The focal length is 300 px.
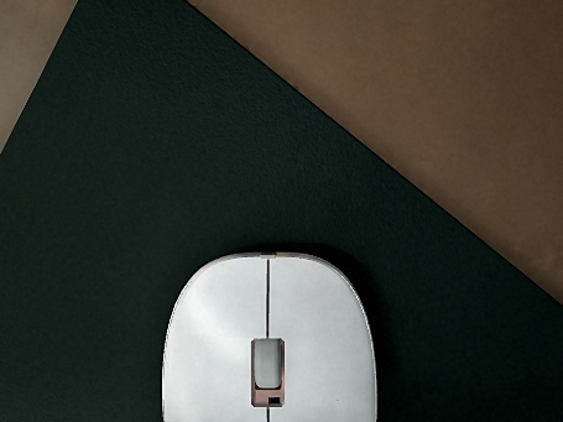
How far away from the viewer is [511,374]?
97mm

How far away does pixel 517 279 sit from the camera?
9.0cm

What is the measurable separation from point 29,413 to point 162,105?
118 millimetres

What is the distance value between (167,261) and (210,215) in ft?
0.067

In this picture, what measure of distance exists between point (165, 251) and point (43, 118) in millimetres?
49

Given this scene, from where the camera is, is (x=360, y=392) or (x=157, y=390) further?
(x=157, y=390)

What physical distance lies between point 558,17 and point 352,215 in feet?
0.246

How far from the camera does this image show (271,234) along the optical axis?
3.51 inches

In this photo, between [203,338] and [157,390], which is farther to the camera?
[157,390]

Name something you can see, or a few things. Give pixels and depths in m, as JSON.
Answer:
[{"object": "white mouse", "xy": [232, 374], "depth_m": 0.075}]

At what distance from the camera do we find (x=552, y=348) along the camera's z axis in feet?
0.311

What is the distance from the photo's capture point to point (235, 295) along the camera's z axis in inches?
3.03

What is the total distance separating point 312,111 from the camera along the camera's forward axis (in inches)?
3.21

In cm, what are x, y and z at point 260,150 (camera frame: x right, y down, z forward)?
(-0.6, -1.7, 8.4)

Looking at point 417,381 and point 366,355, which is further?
point 417,381

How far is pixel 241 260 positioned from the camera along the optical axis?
3.08 inches

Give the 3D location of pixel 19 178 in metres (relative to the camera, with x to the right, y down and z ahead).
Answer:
(-0.075, -0.009, 0.088)

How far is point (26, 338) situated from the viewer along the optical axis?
99 mm
